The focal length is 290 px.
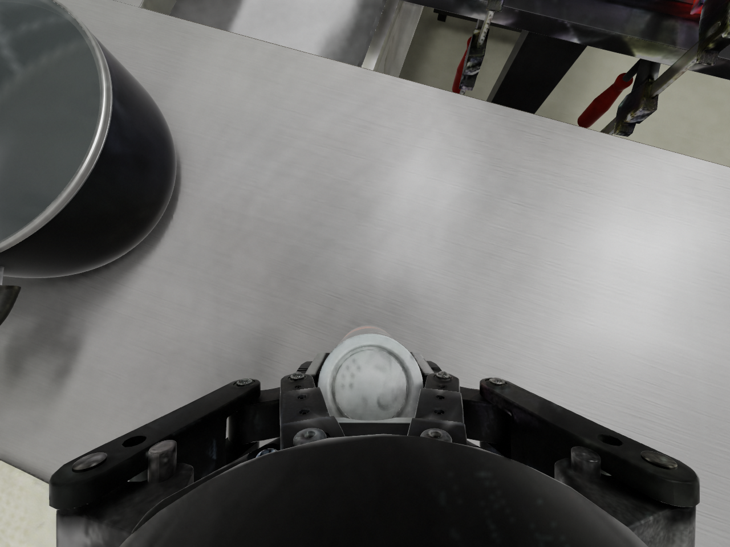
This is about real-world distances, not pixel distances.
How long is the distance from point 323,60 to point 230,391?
1.290ft

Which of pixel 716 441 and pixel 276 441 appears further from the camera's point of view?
pixel 716 441

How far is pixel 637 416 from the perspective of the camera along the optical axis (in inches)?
11.39

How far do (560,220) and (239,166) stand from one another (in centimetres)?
36.4

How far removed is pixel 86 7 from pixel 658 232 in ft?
2.417

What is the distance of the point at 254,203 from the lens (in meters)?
0.332

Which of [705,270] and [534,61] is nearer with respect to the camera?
[705,270]

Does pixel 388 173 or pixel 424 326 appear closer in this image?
pixel 424 326

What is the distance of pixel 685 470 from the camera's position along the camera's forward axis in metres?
0.061

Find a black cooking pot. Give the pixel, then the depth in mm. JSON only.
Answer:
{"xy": [133, 149], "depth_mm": 256}

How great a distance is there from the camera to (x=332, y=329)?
0.309m

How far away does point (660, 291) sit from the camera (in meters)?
0.307

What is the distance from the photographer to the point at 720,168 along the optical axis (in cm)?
32.5

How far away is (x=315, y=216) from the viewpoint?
1.075 feet

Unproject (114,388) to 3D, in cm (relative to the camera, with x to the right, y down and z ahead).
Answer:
(-26.0, 12.0, 30.5)

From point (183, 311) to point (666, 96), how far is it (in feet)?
6.702

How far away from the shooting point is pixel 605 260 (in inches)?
12.32

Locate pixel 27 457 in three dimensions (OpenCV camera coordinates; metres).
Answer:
(-0.340, 0.186, 0.297)
